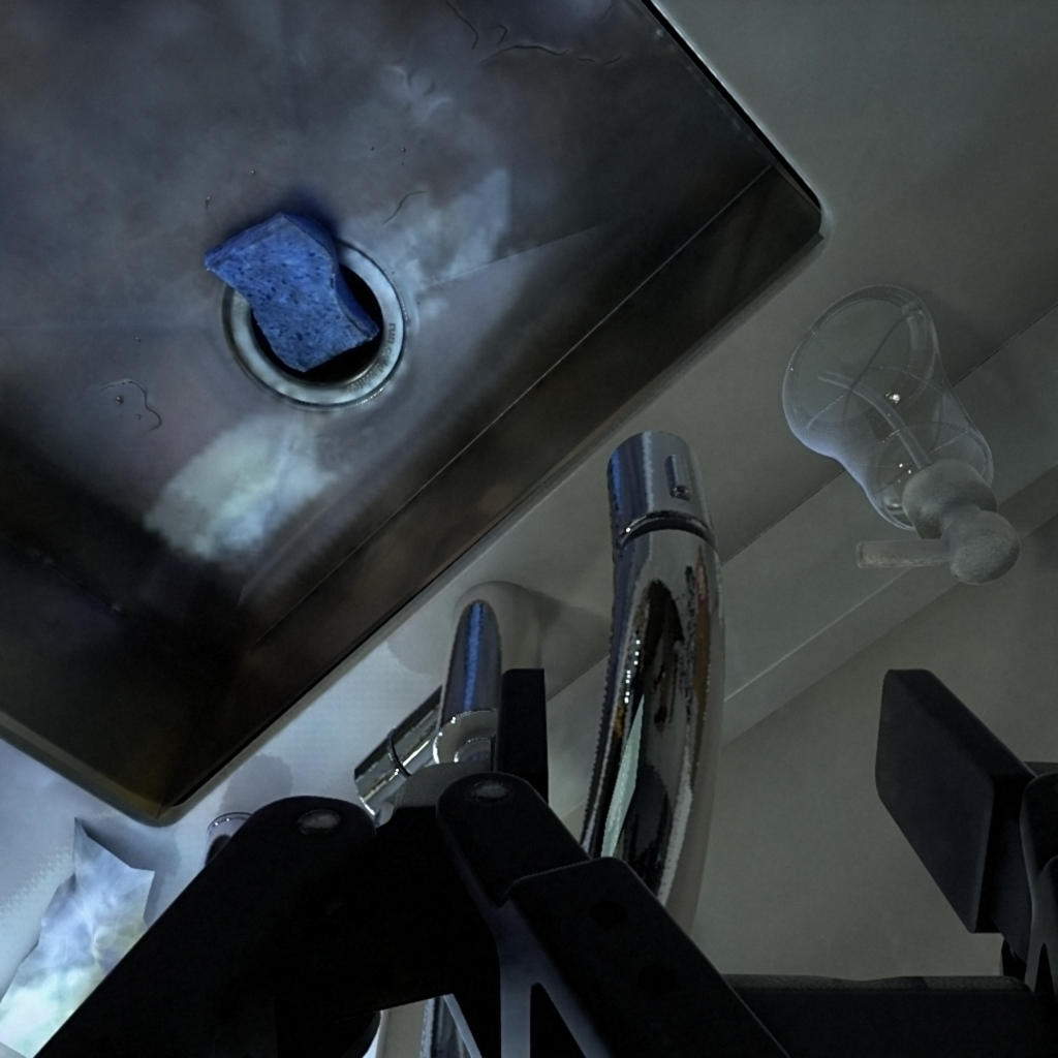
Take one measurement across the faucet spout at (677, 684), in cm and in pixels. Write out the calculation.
Actual size ≈ 2.7 cm
Endpoints: (605, 679), (724, 688)
Apparent size = √((724 − 605)² + (688 − 679)²) = 119 px
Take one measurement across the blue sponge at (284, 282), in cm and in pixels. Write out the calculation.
Actual size ≈ 10.3 cm
Endpoints: (254, 226), (327, 361)
Apparent size = √((327 − 254)² + (361 − 226)²) = 153 px
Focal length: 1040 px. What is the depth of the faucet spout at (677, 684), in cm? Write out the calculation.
Depth = focal length × actual size ÷ apparent size = 1040 × 2.7 ÷ 119 = 23.6 cm
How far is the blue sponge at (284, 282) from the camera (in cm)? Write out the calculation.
Depth = focal length × actual size ÷ apparent size = 1040 × 10.3 ÷ 153 = 70.0 cm
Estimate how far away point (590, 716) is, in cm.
58.4
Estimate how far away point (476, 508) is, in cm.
62.1
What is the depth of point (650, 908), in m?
0.089
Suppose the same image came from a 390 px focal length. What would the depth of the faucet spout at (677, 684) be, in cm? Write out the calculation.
Depth = focal length × actual size ÷ apparent size = 390 × 2.7 ÷ 119 = 8.8 cm
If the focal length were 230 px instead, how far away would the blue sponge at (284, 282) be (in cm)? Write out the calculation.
Depth = focal length × actual size ÷ apparent size = 230 × 10.3 ÷ 153 = 15.5 cm
